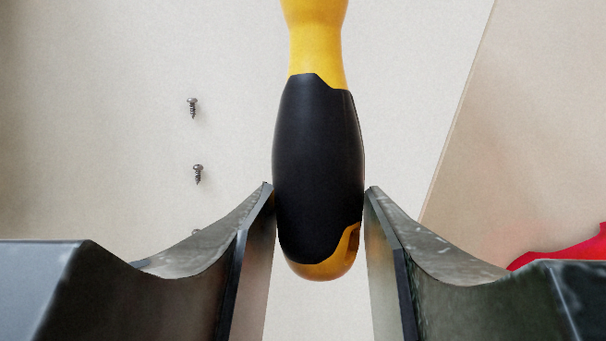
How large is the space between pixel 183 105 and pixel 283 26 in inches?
3.00

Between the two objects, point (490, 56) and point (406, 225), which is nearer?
point (406, 225)

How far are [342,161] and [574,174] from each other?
2.441 ft

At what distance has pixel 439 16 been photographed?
24.8cm

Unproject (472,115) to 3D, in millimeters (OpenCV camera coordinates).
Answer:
(289, -93, 691)

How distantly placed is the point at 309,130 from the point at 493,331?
0.09 m

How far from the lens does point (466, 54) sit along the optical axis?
251 mm

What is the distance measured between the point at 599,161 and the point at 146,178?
0.77 m

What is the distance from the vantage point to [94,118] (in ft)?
0.80

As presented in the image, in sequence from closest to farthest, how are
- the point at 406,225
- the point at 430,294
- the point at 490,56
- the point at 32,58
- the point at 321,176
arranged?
1. the point at 430,294
2. the point at 406,225
3. the point at 321,176
4. the point at 32,58
5. the point at 490,56

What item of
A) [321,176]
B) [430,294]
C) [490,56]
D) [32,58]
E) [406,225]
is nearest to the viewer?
[430,294]

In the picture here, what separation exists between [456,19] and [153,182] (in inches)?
8.26

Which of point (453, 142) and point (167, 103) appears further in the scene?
point (453, 142)

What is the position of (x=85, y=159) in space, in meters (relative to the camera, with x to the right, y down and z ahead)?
(-0.129, -0.007, 0.247)

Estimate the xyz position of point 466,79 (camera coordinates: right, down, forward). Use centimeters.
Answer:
(10.3, -5.8, 25.4)

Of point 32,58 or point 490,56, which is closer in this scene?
point 32,58

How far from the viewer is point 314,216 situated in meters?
0.13

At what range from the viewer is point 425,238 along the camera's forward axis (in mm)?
93

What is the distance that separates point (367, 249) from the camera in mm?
138

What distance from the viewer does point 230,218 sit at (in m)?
0.11

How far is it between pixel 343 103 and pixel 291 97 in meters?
0.02

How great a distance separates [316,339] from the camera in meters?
0.27

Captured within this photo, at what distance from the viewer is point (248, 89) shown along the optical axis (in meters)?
0.25
